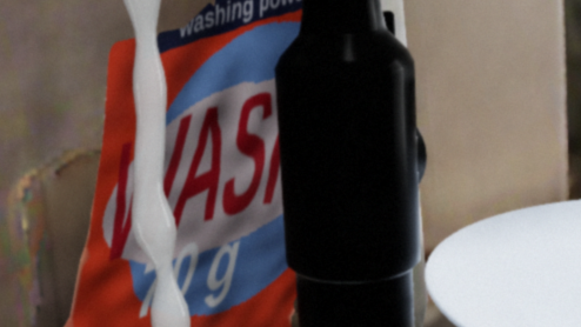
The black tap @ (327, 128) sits 0.32 meters from the camera.
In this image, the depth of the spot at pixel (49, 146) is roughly 0.39 meters.
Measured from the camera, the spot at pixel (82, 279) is 0.35 meters away.
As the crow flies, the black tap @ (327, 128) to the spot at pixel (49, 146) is 0.13 meters.
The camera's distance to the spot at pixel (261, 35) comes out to 0.34 meters.
